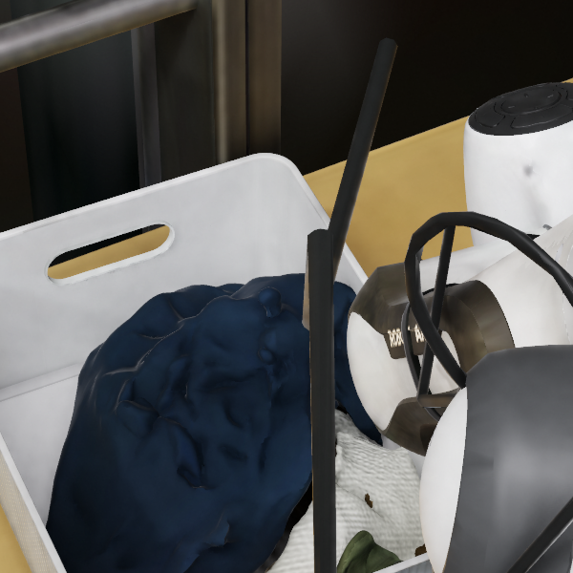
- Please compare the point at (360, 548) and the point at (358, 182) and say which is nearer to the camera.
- the point at (358, 182)
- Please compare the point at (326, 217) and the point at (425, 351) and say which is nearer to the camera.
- the point at (425, 351)
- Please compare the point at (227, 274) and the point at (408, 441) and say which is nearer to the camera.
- the point at (408, 441)
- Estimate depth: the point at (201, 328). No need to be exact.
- 1.6 m
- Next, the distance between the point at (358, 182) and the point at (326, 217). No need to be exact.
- 0.7 m
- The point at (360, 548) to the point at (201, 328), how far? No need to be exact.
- 0.2 m
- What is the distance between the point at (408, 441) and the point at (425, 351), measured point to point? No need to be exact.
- 0.2 m
